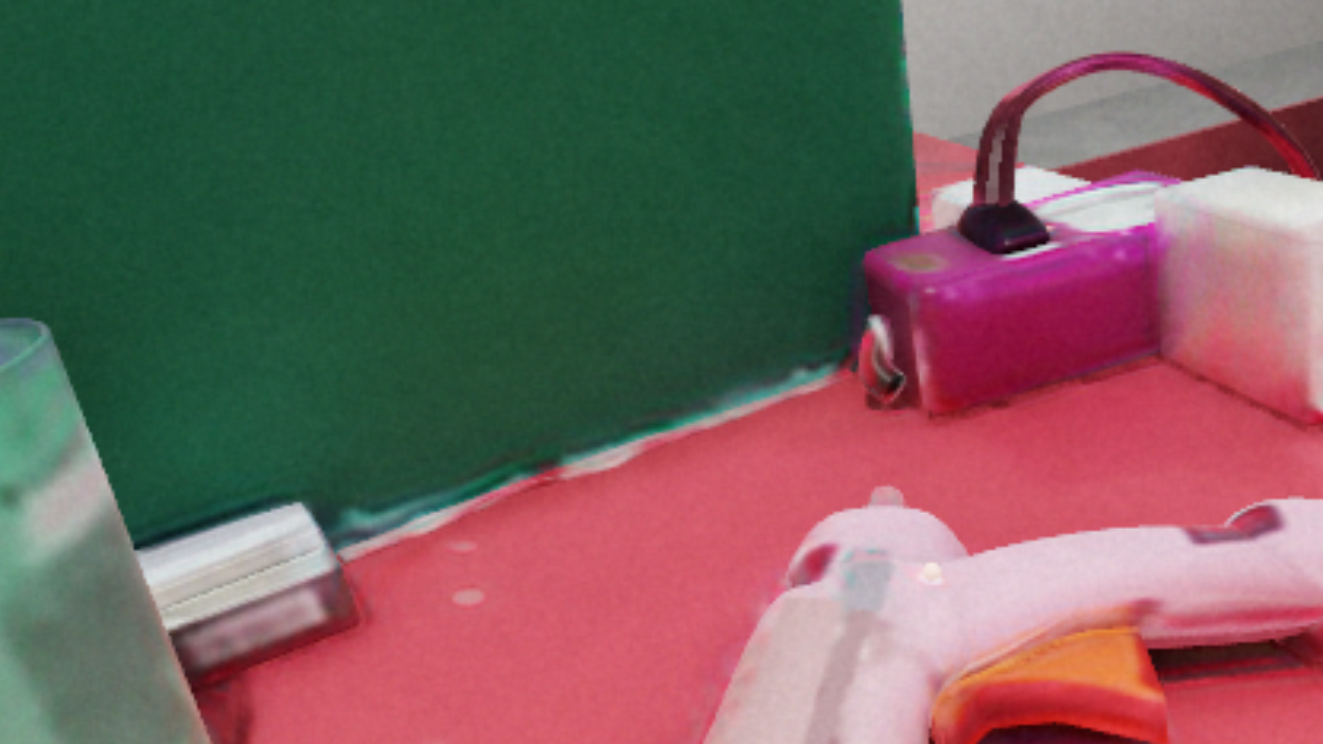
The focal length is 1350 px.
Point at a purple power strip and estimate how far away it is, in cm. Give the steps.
Pixel: (1089, 294)
Edges: (862, 338), (1156, 252)
Size in pixels = sqrt((1156 - 862)^2 + (338 - 252)^2) = 306 px
Actual size: about 7.8 cm
Distance from the camera = focal length * actual size / size in pixels = 1350 * 7.8 / 306 = 34.4 cm
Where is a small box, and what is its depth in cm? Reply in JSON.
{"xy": [252, 605], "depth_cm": 29.3}
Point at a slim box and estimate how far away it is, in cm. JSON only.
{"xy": [198, 564], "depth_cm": 30.0}
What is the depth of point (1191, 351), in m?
0.34
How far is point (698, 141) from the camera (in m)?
0.34
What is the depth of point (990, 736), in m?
0.23
